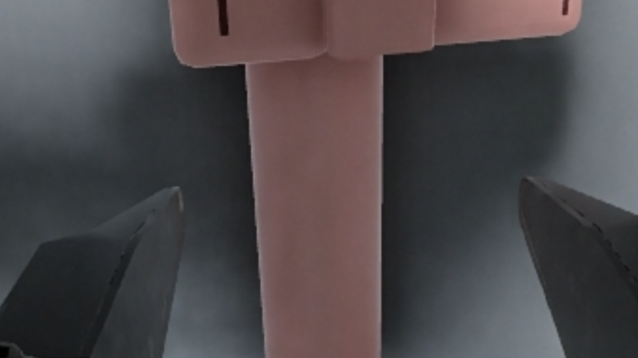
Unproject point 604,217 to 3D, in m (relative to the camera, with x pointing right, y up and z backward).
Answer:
(0.035, -0.005, -0.106)

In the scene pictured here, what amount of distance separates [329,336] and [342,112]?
49 millimetres

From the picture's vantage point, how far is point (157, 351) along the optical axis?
0.109 metres

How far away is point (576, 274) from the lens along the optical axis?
0.348 feet

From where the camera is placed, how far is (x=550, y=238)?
118 millimetres

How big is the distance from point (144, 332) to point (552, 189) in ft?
0.202

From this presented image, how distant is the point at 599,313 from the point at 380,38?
0.065 m

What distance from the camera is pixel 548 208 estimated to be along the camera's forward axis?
11.9 cm

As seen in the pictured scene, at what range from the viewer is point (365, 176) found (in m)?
0.168

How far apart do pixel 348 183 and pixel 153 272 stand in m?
0.064

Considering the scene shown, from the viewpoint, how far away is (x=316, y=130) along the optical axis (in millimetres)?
160

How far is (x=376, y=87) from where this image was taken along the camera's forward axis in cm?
16.5

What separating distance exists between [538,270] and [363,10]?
0.168 ft

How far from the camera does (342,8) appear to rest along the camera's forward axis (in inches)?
5.59

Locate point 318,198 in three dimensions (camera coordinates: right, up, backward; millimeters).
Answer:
(0, -4, -166)

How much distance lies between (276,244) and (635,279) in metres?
0.093

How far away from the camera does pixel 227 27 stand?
14.7cm

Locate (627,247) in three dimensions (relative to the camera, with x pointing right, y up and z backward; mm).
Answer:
(34, -8, -97)
